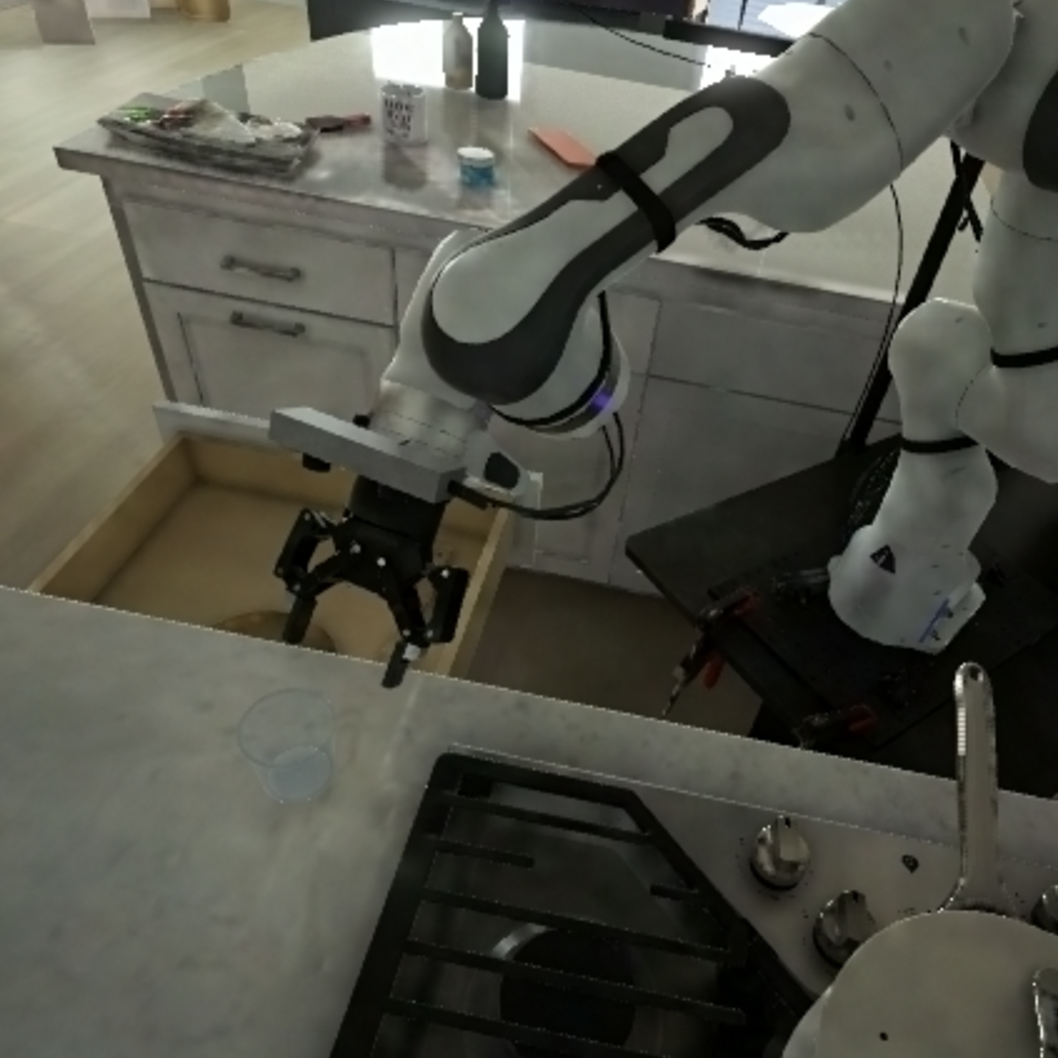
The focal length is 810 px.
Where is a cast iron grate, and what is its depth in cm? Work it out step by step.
Position in the image: (351, 1056)
Opposite edges: (358, 978), (737, 1057)
Span in the image = √((737 − 358)² + (1057 − 978)²) = 387 px
Actual span ≈ 24.5 cm
Distance = focal length × actual span / span in the image = 810 × 24.5 / 387 = 51.3 cm
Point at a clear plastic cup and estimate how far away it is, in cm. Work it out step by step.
Position in the image: (296, 736)
Opposite edges: (287, 687), (287, 802)
Span in the image = 802 − 687 = 115 px
Actual span ≈ 8.6 cm
Distance = focal length × actual span / span in the image = 810 × 8.6 / 115 = 60.6 cm
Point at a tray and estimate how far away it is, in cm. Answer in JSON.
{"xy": [196, 151], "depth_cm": 147.5}
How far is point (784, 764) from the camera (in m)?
0.70
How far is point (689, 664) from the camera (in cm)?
109.7
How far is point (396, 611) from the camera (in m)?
0.61
